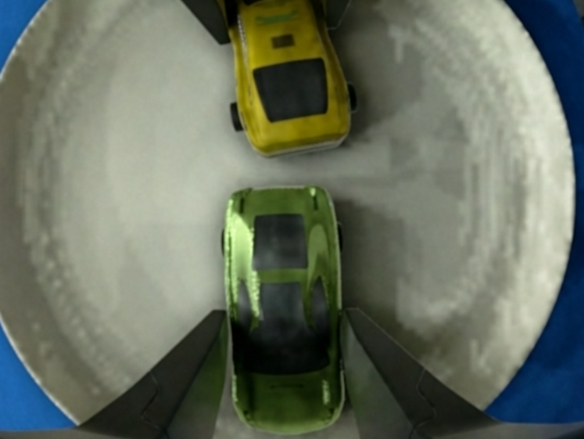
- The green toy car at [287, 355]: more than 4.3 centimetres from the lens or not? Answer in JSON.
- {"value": true}
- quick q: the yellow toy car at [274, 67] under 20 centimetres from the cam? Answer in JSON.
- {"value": true}
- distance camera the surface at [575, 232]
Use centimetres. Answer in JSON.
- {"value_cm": 12.0}
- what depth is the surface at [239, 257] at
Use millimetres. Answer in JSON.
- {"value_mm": 100}
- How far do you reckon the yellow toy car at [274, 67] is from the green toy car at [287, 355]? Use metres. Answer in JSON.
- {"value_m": 0.078}
